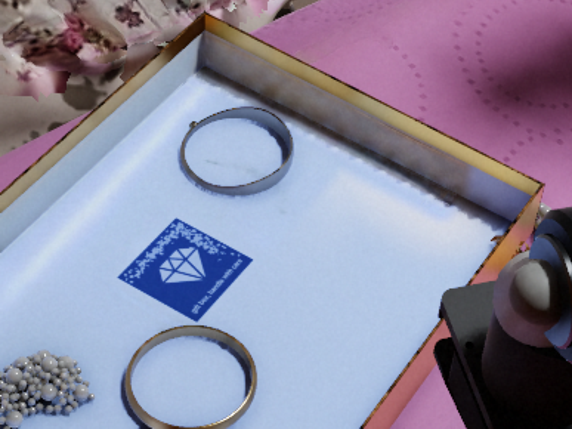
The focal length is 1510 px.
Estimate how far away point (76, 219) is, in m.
0.83
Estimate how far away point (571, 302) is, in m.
0.53
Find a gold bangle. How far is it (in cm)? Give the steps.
Pixel: (244, 409)
Endpoints: (126, 377), (256, 377)
Apparent size = 256 - 126 = 130 px
Actual size ≈ 6.5 cm
Depth = focal length · actual size / apparent size = 1510 · 6.5 / 130 = 75.5 cm
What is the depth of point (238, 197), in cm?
86.0
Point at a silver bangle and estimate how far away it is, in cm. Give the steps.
Pixel: (280, 126)
Endpoints: (183, 166), (292, 138)
Apparent size = √((292 - 183)² + (166 - 138)²) = 113 px
Actual size ≈ 6.5 cm
Depth = focal length · actual size / apparent size = 1510 · 6.5 / 113 = 86.9 cm
